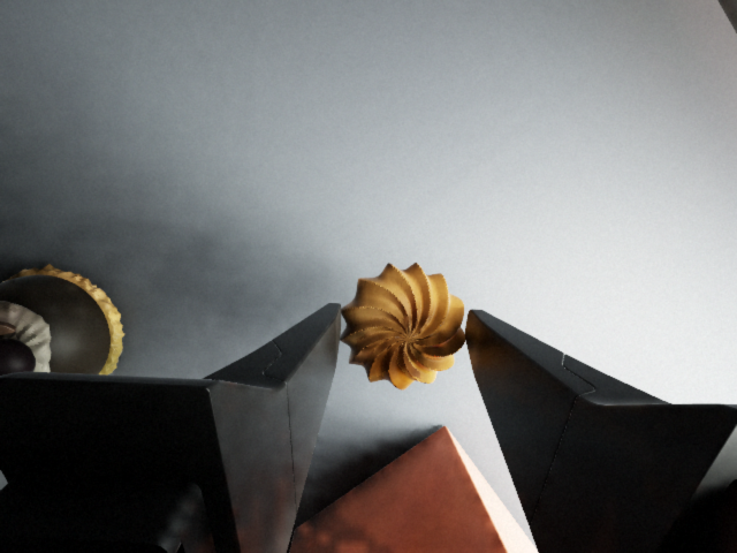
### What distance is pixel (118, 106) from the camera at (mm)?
153 mm

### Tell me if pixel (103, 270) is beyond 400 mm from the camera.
nope

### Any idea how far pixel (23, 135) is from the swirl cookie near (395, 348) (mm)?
198 mm

